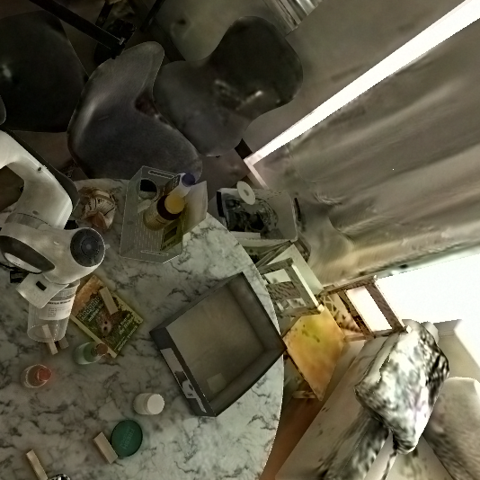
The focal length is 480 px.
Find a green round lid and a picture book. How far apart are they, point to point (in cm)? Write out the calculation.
Green round lid: pixel (128, 439), depth ~ 123.5 cm
Picture book: pixel (112, 325), depth ~ 131.5 cm
Gap in the image plane ~ 27.4 cm
Depth gap = 131.5 - 123.5 = 8.0 cm
Straight-line distance = sqrt(gap in the image plane**2 + depth gap**2) = sqrt(27.4**2 + 8.0**2) = 28.5 cm
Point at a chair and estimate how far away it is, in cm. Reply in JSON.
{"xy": [19, 81], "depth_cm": 177.1}
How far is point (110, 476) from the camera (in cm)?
118.8
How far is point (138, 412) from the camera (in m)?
1.26
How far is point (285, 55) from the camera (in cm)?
208.6
